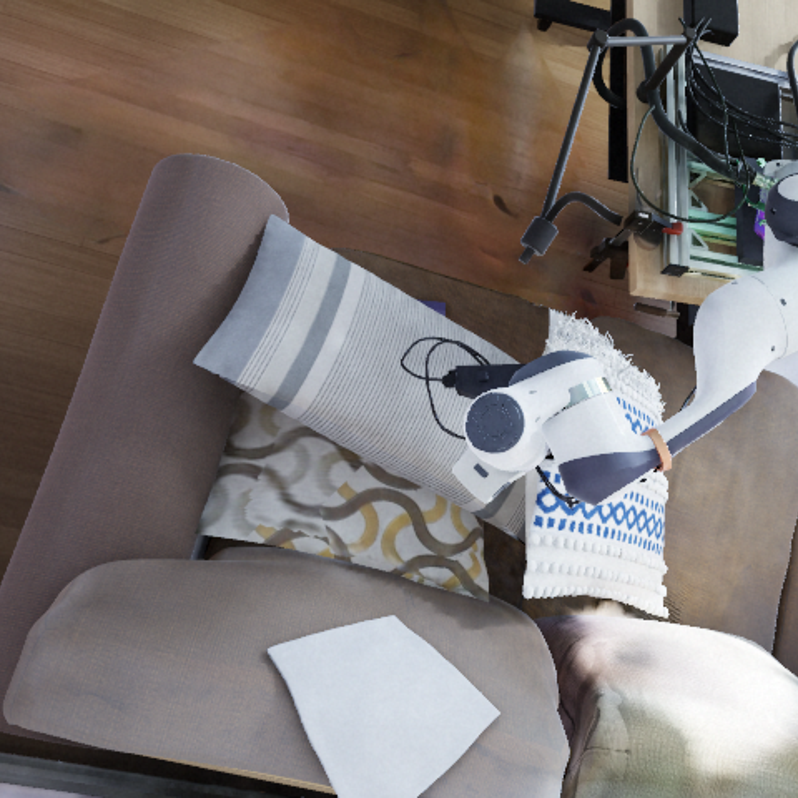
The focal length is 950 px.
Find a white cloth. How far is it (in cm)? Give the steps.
Pixel: (368, 704)
Edge pixels: (353, 623), (432, 782)
Apparent span = sqrt((432 - 353)**2 + (782 - 623)**2) = 178 px
Physical span ~ 22.7 cm
Distance = focal length * physical span / apparent span = 950 * 22.7 / 178 = 121.2 cm
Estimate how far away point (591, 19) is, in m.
2.58
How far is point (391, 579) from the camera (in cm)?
144.0
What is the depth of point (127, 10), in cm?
230.0
